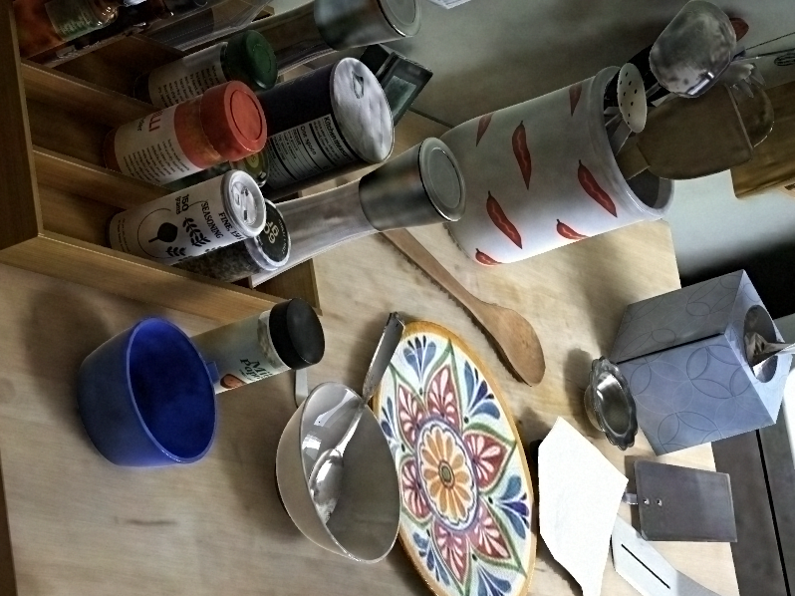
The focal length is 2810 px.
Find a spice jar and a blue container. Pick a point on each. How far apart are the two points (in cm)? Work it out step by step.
Spice jar: pixel (150, 150), depth ≈ 205.8 cm
Blue container: pixel (169, 417), depth ≈ 205.0 cm
Difference across the image ≈ 19.5 cm
Depth difference = 205.8 - 205.0 = 0.8 cm
Total distance = √(difference across the image² + depth difference²) = √(19.5² + 0.8²) = 19.5 cm
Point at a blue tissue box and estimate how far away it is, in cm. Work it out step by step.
Position in the image: (686, 376)
Edge pixels: (679, 289), (725, 437)
Size in pixels = √((725 - 679)² + (437 - 289)²) = 155 px
Physical size ≈ 15.7 cm
Depth = focal length × physical size / size in pixels = 2810 × 15.7 / 155 = 284.6 cm
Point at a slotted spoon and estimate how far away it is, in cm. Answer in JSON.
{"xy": [634, 82], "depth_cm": 235.9}
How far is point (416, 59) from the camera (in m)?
2.442
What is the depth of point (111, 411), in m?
1.963
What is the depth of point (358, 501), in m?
2.230
